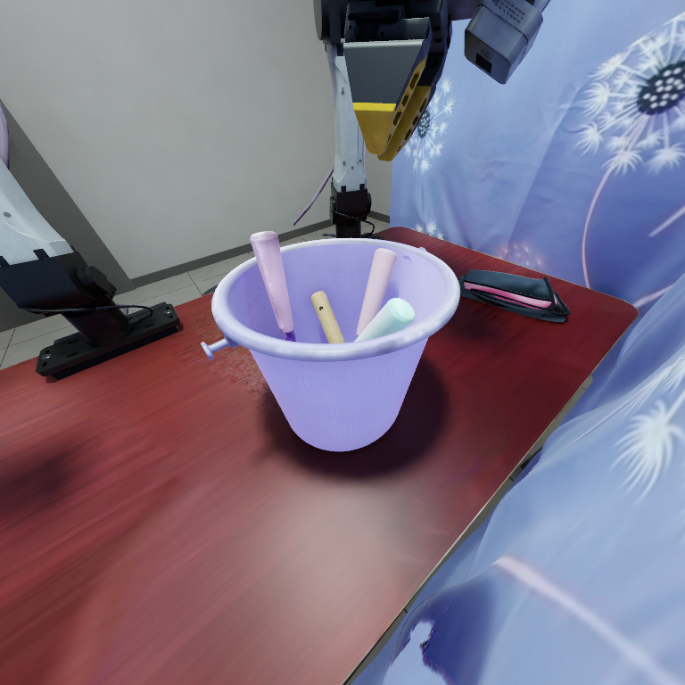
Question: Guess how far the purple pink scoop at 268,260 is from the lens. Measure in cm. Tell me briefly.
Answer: Roughly 22.2 centimeters.

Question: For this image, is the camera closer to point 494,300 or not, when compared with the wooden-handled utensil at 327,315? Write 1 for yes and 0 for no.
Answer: 0

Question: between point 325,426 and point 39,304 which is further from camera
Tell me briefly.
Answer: Point 39,304, I'd say.

